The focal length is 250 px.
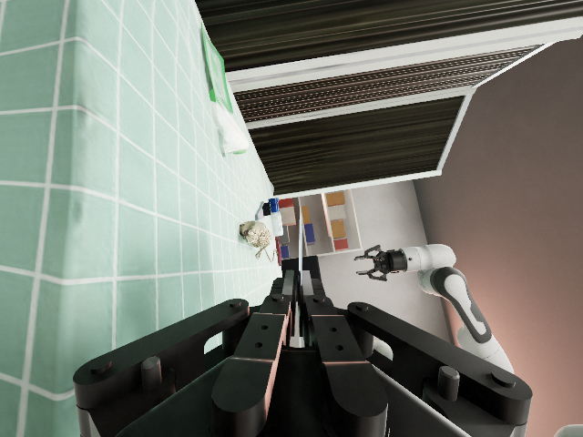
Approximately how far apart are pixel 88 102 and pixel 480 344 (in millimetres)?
1075

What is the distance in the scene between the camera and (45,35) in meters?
0.146

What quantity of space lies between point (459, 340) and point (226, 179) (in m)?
0.944

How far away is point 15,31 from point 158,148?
0.097m

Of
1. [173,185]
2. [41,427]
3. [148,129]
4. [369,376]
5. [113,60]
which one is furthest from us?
[173,185]

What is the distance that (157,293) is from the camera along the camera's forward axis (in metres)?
0.183

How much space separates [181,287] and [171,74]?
21.8 cm

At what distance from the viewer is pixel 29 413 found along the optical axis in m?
0.104

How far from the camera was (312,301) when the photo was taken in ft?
0.365

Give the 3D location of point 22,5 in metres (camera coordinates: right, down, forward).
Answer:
(-0.163, -0.129, 0.151)

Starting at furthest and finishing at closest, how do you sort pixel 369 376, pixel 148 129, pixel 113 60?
pixel 148 129 > pixel 113 60 > pixel 369 376

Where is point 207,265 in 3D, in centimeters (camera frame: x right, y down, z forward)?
(-9.7, 5.4, 28.6)

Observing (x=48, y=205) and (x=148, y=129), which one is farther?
(x=148, y=129)

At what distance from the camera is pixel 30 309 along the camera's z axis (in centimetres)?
11.3

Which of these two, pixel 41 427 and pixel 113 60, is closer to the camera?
pixel 41 427

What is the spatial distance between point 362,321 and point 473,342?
3.159ft

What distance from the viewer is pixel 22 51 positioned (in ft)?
0.474

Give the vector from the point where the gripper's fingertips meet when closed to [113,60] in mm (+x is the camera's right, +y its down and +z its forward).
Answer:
(-126, -152, 20)

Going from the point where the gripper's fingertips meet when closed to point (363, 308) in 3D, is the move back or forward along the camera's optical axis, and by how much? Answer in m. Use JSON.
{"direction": "back", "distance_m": 0.048}

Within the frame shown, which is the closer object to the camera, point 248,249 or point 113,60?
point 113,60

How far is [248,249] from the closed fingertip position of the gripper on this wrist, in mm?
392

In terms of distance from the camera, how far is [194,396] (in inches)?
2.48

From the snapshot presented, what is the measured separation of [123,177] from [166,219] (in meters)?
0.055

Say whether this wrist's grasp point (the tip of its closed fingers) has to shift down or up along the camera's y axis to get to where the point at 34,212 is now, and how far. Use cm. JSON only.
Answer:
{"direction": "up", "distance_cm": 4.6}

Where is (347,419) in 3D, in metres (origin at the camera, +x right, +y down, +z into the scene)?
(0.011, 0.041, 0.050)

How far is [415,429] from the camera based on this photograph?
2.18 inches

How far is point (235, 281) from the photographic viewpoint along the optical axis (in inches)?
15.36
